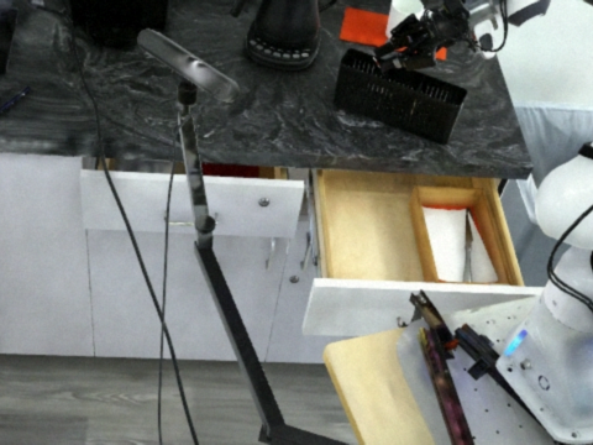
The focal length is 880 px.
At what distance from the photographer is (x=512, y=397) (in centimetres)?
140.5

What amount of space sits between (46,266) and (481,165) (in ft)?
3.218

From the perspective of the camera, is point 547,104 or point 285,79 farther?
point 547,104

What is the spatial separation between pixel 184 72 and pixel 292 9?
684 millimetres

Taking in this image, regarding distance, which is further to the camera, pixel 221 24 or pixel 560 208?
pixel 221 24

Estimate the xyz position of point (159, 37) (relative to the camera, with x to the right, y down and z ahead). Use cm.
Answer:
(-19.5, -26.3, 125.5)

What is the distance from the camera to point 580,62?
2.417 meters

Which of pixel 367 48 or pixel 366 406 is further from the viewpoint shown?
pixel 367 48

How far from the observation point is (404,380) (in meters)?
1.412

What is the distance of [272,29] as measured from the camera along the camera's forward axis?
1894mm

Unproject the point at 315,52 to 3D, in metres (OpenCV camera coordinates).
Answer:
(0.042, -0.370, 1.933)

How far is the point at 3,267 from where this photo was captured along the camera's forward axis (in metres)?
1.979

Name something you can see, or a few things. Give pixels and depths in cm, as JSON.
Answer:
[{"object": "cabinet door", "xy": [8, 258], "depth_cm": 195.7}, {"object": "black electric kettle", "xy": [279, 29], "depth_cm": 188.8}, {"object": "red napkin", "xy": [355, 19], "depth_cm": 207.0}, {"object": "black cutlery holder", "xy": [421, 108], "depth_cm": 177.6}]

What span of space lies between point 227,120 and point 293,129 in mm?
134

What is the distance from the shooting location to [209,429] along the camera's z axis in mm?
2278

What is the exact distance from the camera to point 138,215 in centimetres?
179.6

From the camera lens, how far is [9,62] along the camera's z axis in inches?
71.54

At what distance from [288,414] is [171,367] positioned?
1.118ft
